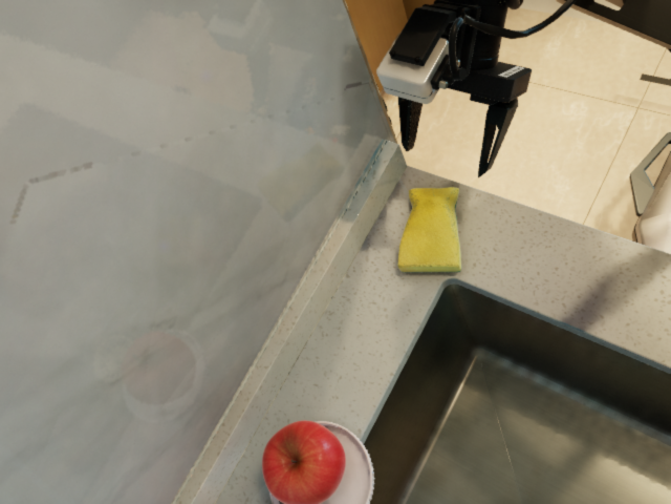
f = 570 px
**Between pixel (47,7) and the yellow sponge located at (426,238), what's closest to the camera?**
pixel (47,7)

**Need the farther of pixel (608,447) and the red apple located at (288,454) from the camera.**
pixel (608,447)

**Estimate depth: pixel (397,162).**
approximately 61.5 centimetres

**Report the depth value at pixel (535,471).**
approximately 67.3 centimetres

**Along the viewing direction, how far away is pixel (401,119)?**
approximately 53.1 centimetres

